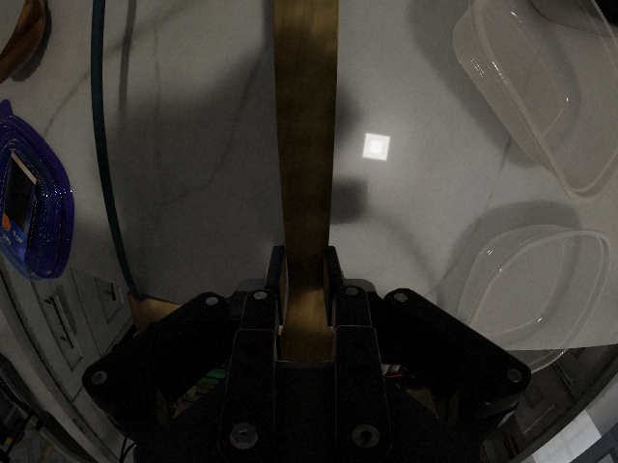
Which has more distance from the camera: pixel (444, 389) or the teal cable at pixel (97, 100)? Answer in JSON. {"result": "teal cable at pixel (97, 100)"}
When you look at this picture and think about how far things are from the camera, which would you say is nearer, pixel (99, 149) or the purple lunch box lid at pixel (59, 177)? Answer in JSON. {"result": "pixel (99, 149)"}
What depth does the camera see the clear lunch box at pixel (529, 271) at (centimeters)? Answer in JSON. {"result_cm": 21.3}
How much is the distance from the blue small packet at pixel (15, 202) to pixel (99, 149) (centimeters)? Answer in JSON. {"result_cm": 16.5}
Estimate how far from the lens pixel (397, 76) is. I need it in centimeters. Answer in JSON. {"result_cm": 15.9}
